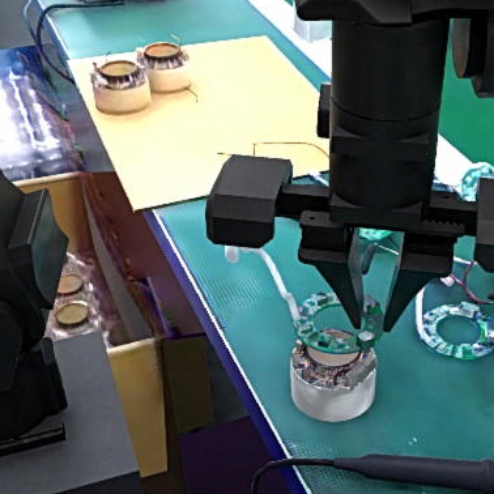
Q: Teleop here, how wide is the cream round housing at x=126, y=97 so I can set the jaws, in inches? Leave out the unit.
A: 2.2
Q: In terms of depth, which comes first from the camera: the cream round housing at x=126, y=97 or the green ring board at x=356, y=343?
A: green ring board
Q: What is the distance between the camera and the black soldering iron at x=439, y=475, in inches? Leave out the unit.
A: 20.4
